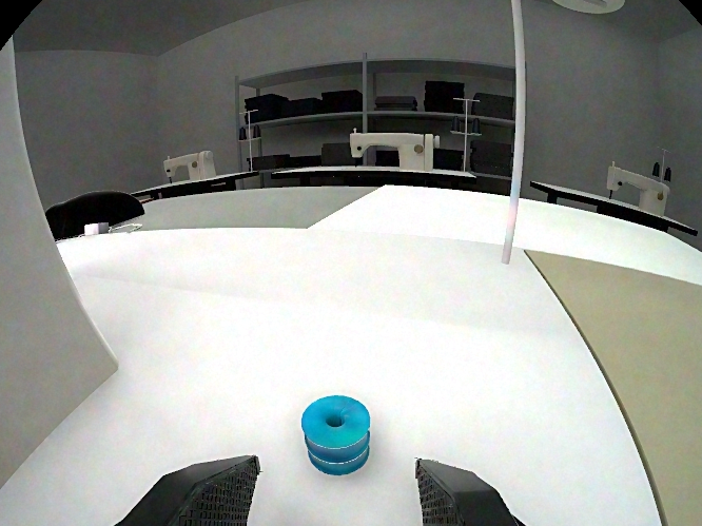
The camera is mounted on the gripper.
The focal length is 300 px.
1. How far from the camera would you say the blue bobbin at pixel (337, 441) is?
78 mm.
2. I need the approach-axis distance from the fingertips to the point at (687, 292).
144 mm.
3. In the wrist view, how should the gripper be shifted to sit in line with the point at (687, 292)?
Right 394 mm; up 41 mm.
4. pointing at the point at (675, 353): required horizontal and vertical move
Right 217 mm; up 2 mm.
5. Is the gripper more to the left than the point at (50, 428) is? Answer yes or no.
No.
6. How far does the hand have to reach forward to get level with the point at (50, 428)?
8 mm.
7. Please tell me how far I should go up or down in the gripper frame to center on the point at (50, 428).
Down 17 mm.
